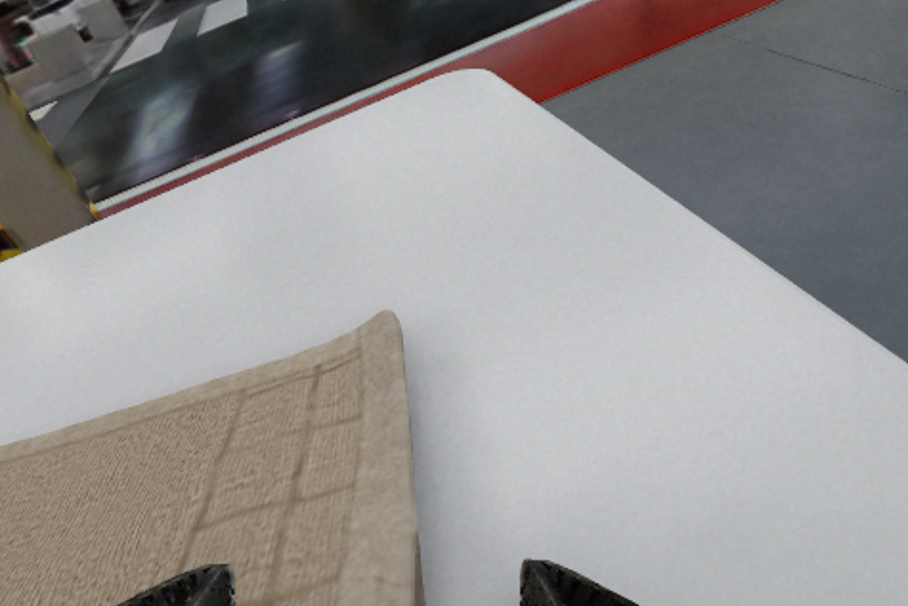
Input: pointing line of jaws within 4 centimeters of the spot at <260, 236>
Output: No.
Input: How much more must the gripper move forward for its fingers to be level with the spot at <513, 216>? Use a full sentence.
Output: In the pointing direction, the distance still to close between the jaws and the spot at <513, 216> is 17.6 centimeters.
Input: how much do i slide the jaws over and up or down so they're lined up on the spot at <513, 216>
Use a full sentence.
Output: To center the spot at <513, 216> on the tool axis, the gripper moves 6.0 centimeters right and 3.8 centimeters up.
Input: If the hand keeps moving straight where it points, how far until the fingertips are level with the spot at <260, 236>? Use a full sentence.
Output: The gripper's remaining advance to be level with the spot at <260, 236> is 24.5 centimeters.
